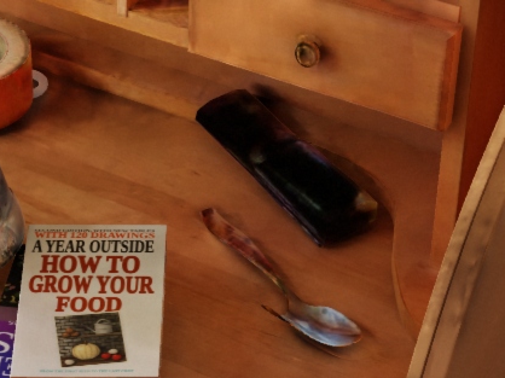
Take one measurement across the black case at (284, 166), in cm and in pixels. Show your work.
Real size ≈ 5.3 cm
Edge pixels: (263, 188), (309, 142)
Size in the image = sqrt((309 - 263)^2 + (188 - 142)^2) = 65 px
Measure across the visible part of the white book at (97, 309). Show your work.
Real size ≈ 10.6 cm
Edge pixels: (18, 307), (163, 312)
Size in the image = sqrt((163 - 18)^2 + (312 - 307)^2) = 145 px
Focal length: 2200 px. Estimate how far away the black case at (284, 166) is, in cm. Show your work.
Depth = focal length * real size / size in the image = 2200 * 5.3 / 65 = 179.4 cm
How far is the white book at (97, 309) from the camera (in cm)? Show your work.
Depth = focal length * real size / size in the image = 2200 * 10.6 / 145 = 160.8 cm
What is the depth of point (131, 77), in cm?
188.6
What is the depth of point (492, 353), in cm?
139.1
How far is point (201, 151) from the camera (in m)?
1.83
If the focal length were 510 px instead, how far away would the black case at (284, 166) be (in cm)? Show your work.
Depth = focal length * real size / size in the image = 510 * 5.3 / 65 = 41.6 cm
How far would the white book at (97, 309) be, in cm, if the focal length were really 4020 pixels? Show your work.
Depth = focal length * real size / size in the image = 4020 * 10.6 / 145 = 293.9 cm
